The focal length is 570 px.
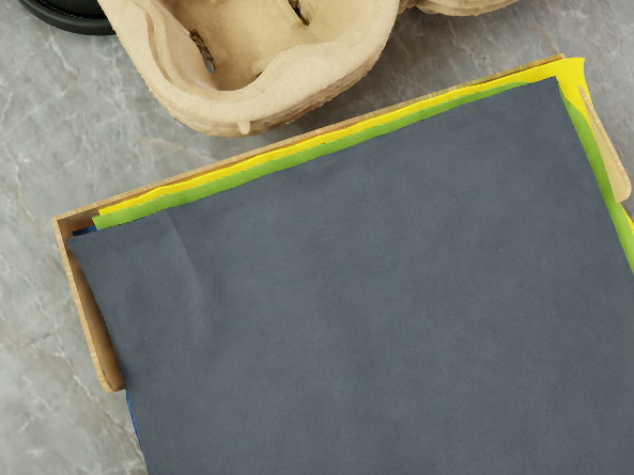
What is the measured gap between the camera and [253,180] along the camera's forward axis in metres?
0.212

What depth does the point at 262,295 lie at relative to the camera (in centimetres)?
21.1

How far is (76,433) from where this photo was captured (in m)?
0.247

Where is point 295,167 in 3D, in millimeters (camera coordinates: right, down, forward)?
(-8, -26, 215)

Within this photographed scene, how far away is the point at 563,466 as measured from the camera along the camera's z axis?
206mm

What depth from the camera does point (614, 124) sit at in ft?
0.934

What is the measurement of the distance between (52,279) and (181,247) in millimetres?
83

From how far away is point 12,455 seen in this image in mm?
245

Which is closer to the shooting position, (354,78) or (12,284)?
(354,78)

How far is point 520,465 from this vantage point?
0.207 m

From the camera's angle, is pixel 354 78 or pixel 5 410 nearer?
pixel 354 78

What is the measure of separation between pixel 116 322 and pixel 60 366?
0.068 meters

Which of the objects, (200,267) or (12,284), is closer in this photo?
(200,267)

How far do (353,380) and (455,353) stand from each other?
4.0cm

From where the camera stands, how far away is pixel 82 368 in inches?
9.89

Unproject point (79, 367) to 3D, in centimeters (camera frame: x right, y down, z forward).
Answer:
(-10.1, 5.6, 25.1)

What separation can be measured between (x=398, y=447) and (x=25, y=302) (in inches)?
6.63

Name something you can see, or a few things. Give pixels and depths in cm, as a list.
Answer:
- brown cardboard box (96,337): 20.1 cm
